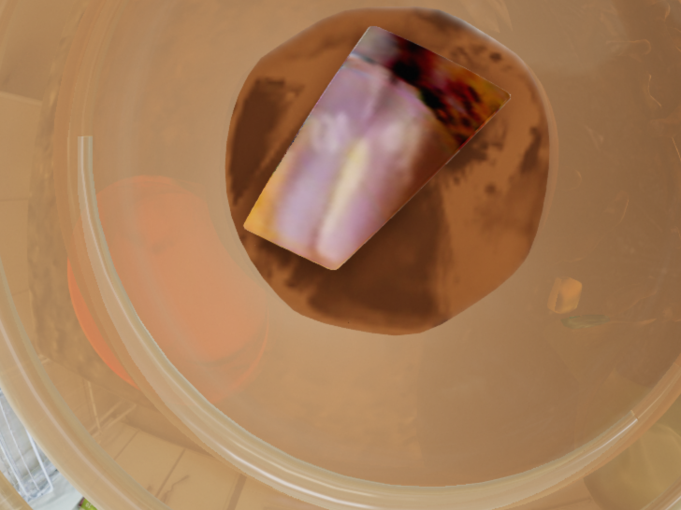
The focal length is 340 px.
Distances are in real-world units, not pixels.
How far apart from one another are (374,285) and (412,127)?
3.4cm

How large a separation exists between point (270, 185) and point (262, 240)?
0.043ft

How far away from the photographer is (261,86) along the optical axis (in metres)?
0.064

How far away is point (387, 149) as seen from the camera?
61mm

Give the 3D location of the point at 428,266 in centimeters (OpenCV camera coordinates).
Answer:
(1.9, 0.3, 7.2)

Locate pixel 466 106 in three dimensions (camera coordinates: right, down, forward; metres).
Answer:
(0.025, -0.029, 0.059)

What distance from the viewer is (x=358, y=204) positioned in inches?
2.51

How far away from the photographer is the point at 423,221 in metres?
0.070

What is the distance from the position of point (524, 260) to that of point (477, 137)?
31 millimetres

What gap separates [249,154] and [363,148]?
0.080ft

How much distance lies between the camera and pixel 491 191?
0.071 meters

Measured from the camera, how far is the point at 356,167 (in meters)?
0.062

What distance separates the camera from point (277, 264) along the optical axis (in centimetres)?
7.2

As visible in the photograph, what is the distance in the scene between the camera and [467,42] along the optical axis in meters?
0.059
